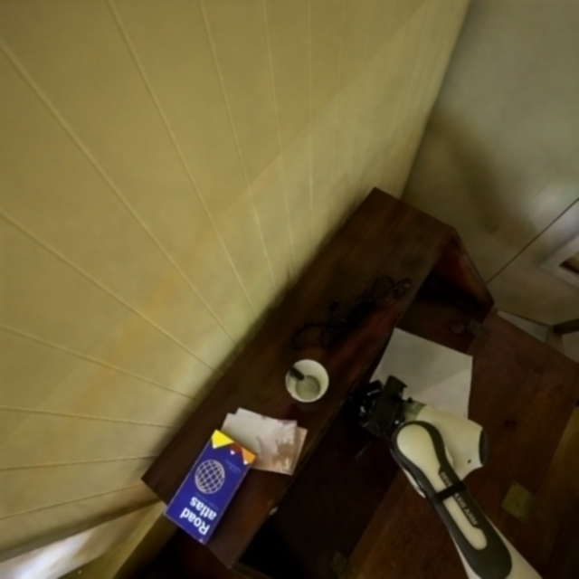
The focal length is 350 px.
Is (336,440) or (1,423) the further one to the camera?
(336,440)

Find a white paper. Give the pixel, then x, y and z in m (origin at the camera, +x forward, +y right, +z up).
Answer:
(270, 444), at (0.804, -0.043, -0.356)

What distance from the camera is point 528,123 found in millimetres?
1090

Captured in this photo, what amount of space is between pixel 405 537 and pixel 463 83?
134.8 cm

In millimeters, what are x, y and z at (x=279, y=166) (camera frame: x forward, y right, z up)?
(592, -18, 207)

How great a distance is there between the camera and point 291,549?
0.93 meters

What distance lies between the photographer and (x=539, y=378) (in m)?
1.08

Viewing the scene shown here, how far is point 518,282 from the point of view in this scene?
165.0 centimetres

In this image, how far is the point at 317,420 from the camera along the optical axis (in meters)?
0.82

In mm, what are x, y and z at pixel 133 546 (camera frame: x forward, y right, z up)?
(1045, -465, -767)

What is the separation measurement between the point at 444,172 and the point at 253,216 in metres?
1.12

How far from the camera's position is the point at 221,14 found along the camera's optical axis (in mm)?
342

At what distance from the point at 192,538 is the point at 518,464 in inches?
57.02

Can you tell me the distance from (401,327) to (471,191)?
68.9 centimetres

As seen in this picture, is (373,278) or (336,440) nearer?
(373,278)

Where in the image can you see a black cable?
(342, 325)

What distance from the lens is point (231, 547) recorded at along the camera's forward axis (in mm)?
732

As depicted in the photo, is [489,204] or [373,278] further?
[489,204]

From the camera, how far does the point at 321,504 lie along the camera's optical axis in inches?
38.26
